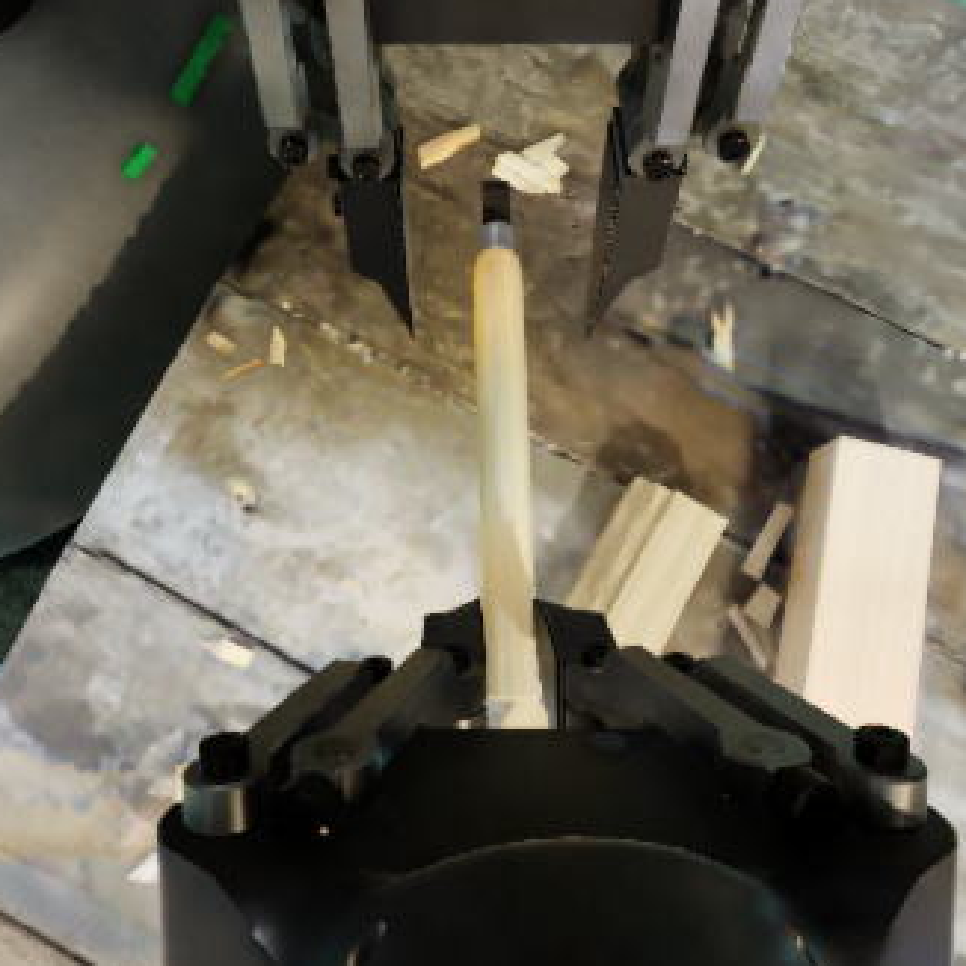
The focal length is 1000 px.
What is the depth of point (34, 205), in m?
0.384
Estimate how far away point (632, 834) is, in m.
0.114
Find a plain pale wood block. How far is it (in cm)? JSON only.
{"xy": [878, 537], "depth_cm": 29.9}
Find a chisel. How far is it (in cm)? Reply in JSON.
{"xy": [496, 247], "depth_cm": 24.6}
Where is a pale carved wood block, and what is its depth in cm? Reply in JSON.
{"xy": [656, 561], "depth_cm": 30.4}
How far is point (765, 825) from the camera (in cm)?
11.6
